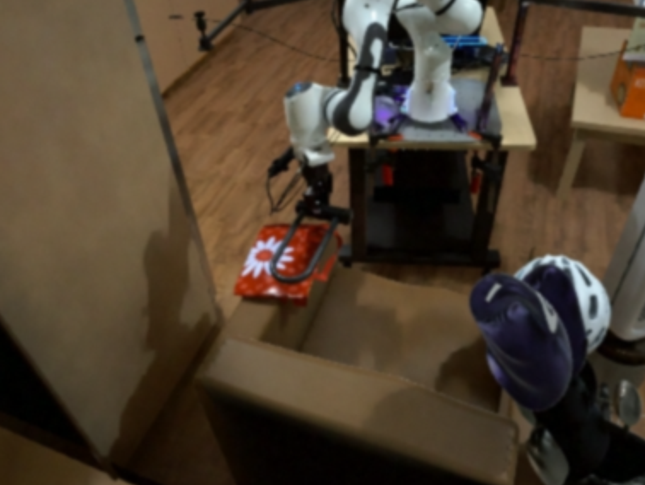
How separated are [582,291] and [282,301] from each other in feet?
2.228

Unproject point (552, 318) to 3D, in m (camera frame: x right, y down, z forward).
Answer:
(0.331, 0.108, 0.790)

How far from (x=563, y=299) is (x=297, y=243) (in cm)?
75.7

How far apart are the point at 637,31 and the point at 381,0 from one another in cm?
146.7

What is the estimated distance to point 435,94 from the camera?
1699mm

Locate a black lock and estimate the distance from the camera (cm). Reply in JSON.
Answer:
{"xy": [342, 214], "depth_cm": 139.5}

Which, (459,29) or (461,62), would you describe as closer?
(459,29)

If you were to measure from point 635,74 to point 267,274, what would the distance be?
5.868 feet

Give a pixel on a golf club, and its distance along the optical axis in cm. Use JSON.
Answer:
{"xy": [623, 403], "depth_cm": 90.9}

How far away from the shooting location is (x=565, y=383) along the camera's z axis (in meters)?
0.803

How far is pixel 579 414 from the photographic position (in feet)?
2.809

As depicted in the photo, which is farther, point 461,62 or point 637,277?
point 461,62

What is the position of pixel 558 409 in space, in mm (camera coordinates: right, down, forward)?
(371, 261, 866)

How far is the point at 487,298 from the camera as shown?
31.84 inches

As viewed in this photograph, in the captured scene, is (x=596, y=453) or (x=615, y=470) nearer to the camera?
(x=596, y=453)

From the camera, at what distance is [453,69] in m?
2.052

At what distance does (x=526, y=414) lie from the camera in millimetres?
961

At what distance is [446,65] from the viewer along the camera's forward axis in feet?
5.395

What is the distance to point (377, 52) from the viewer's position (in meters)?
1.207
